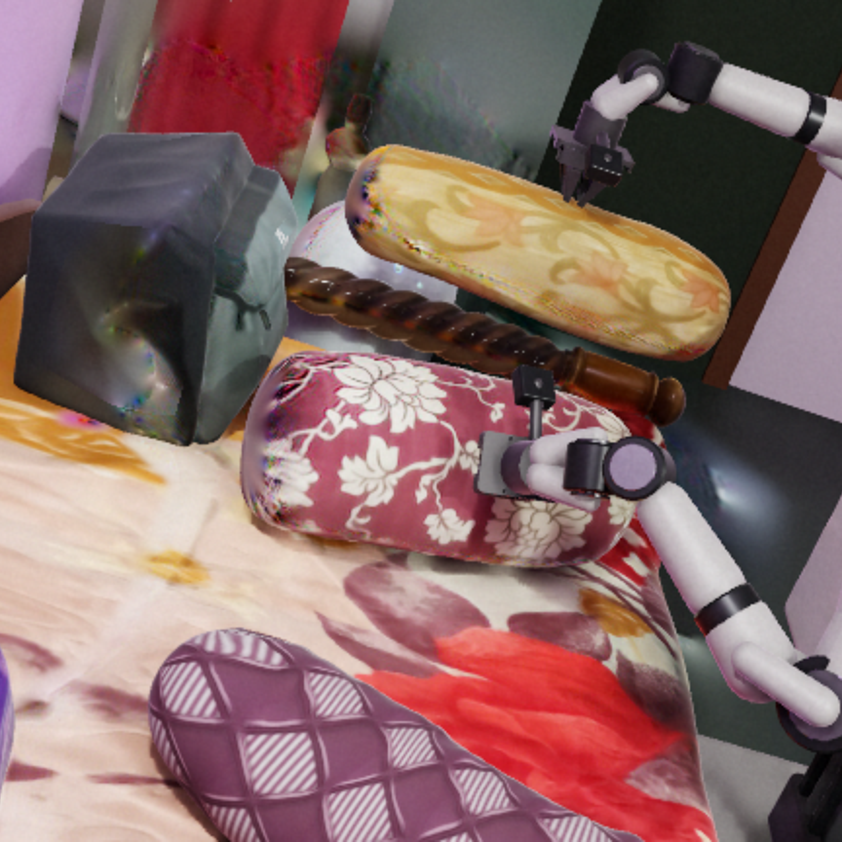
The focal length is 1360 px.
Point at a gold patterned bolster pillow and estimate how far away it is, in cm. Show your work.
Location: (398, 191)
Edges: (348, 185), (726, 321)
Size in pixels = √((726 − 348)² + (321 − 185)²) = 402 px
Real size ≈ 50.4 cm
Depth = focal length × real size / size in pixels = 1360 × 50.4 / 402 = 170.5 cm
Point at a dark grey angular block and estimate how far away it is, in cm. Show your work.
Location: (162, 279)
Edges: (27, 268), (286, 298)
Size in pixels = √((286 − 27)² + (298 − 268)²) = 261 px
Real size ≈ 30.0 cm
Depth = focal length × real size / size in pixels = 1360 × 30.0 / 261 = 156.3 cm
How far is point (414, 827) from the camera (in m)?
1.062
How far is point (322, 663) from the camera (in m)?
1.162
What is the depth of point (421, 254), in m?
1.652
